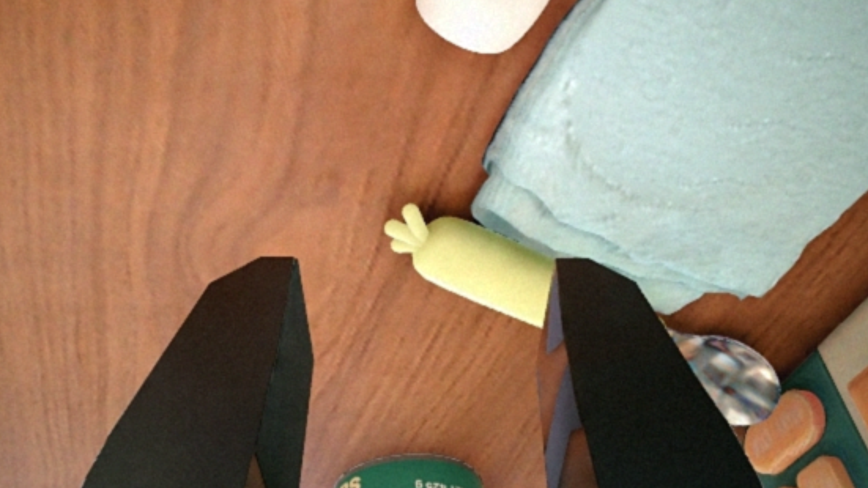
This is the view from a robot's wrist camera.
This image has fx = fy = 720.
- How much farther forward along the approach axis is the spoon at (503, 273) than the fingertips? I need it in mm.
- approximately 68 millimetres
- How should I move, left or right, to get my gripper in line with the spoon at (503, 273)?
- right
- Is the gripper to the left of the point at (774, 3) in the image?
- yes
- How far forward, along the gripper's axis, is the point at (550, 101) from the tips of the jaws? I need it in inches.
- approximately 2.9 inches
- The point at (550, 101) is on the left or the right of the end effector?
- right
